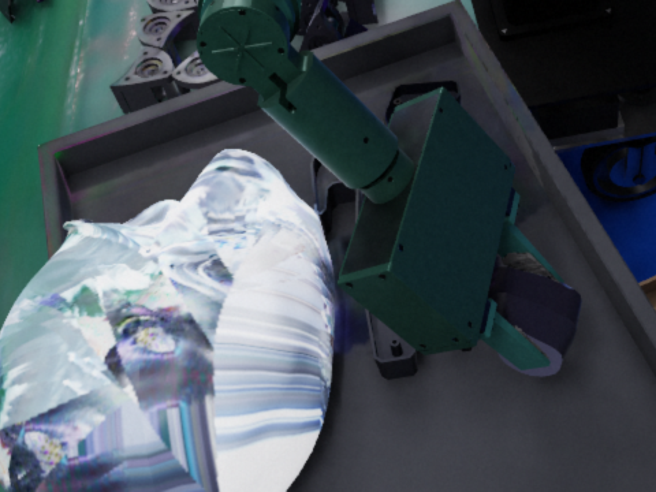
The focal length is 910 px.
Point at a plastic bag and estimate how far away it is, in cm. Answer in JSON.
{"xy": [120, 338], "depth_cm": 62.5}
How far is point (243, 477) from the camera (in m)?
0.622
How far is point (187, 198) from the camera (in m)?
0.743
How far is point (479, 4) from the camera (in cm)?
147.9
